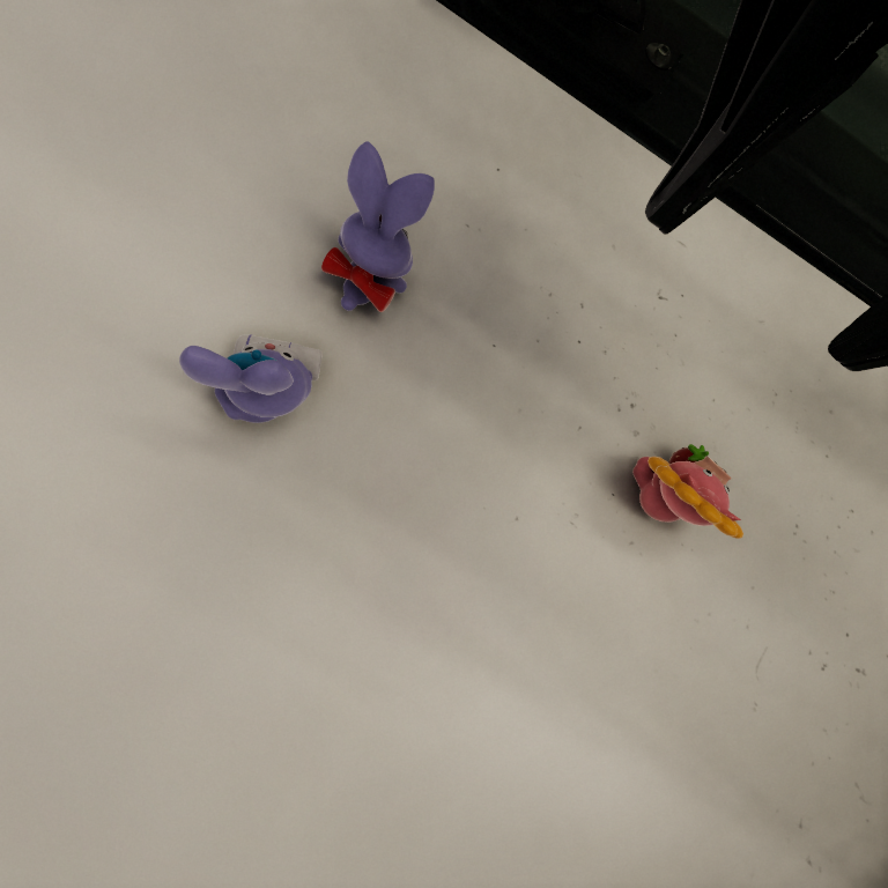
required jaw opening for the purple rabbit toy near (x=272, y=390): 41mm.
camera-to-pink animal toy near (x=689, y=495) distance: 252mm.
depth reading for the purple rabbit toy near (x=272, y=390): 202mm.
